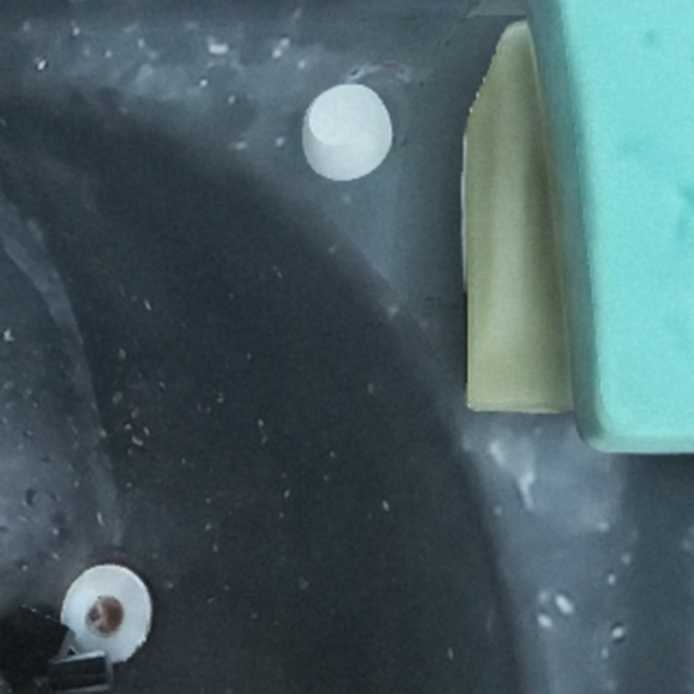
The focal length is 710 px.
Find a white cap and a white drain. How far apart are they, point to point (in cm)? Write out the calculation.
White cap: pixel (329, 135), depth ≈ 20.0 cm
White drain: pixel (98, 610), depth ≈ 44.3 cm
Difference in the image plane ≈ 22.2 cm
Depth difference = 44.3 - 20.0 = 24.3 cm
Total distance = √(difference in the image plane² + depth difference²) = √(22.2² + 24.3²) = 32.9 cm
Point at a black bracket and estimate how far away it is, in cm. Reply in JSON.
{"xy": [51, 675], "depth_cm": 40.2}
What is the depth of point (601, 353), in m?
0.130
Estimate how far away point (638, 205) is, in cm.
13.2
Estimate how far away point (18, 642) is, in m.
0.418
